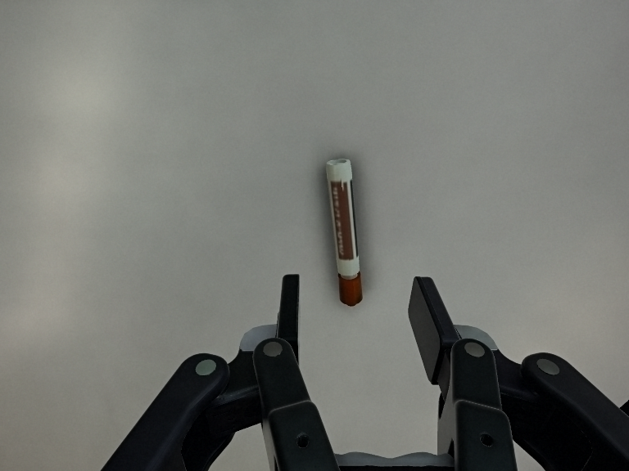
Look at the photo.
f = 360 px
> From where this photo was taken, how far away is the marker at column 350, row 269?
10.9 in
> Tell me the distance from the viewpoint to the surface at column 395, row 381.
13.8 in
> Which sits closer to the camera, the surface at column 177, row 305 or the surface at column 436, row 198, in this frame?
the surface at column 436, row 198
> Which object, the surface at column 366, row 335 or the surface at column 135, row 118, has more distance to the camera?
the surface at column 366, row 335
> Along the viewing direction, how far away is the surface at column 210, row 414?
3.9 in
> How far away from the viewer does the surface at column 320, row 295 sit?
12.3 in
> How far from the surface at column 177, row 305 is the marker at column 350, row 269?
6.3 in
